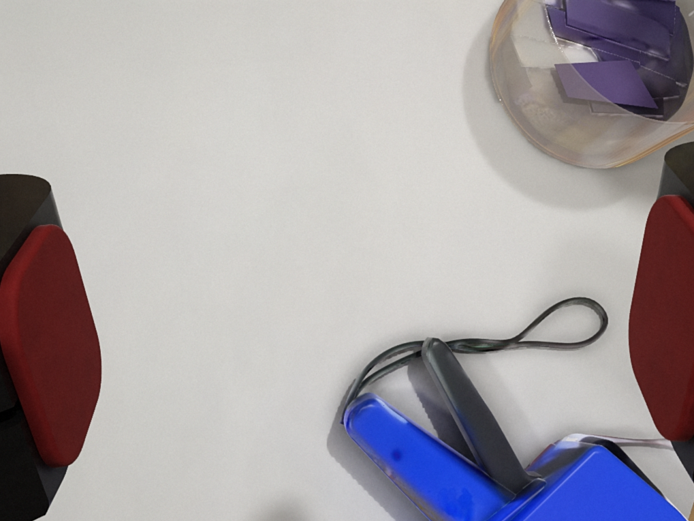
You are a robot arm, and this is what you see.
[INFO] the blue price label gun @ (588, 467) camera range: 0.322 m
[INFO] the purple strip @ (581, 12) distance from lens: 0.362 m
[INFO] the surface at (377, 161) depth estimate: 0.365 m
